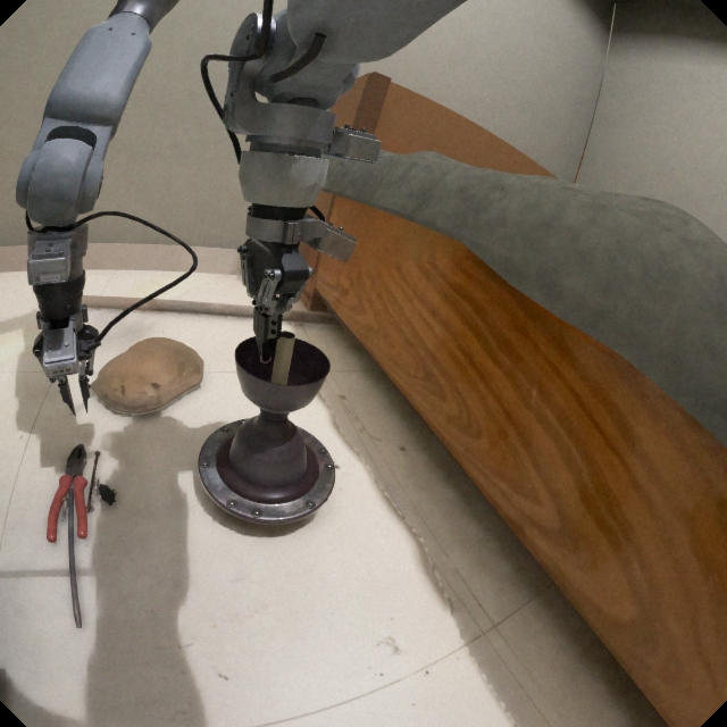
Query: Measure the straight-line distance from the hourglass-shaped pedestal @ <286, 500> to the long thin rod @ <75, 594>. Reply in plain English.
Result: Best guess: 304 mm.
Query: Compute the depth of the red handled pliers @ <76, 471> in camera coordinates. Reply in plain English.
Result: It's roughly 354 mm from the lens.
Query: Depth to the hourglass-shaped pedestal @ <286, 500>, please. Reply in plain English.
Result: It's about 406 mm away.
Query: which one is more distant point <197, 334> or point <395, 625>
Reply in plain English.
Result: It would be point <197, 334>.
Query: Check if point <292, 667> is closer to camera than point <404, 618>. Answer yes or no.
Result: Yes
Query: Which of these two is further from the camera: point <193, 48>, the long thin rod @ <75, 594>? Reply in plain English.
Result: It's point <193, 48>.
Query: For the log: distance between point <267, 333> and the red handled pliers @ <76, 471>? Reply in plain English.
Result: It's about 372 mm.
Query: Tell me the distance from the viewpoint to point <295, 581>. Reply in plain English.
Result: About 358 mm from the camera.
